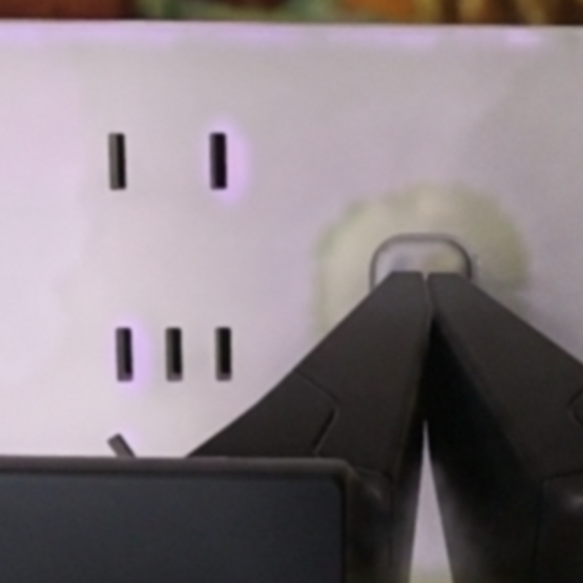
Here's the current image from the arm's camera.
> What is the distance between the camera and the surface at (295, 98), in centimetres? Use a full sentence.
The surface at (295, 98) sits 11 centimetres from the camera.
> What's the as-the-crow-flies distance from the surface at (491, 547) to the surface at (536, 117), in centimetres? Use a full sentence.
From the surface at (491, 547) to the surface at (536, 117) it is 6 centimetres.
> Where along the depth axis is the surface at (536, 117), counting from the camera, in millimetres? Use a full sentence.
The range from the camera to the surface at (536, 117) is 111 millimetres.
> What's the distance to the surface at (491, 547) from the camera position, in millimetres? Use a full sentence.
The z-distance from the camera to the surface at (491, 547) is 73 millimetres.
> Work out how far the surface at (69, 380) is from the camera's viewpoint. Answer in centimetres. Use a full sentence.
The surface at (69, 380) sits 12 centimetres from the camera.
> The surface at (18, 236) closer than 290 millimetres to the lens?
Yes
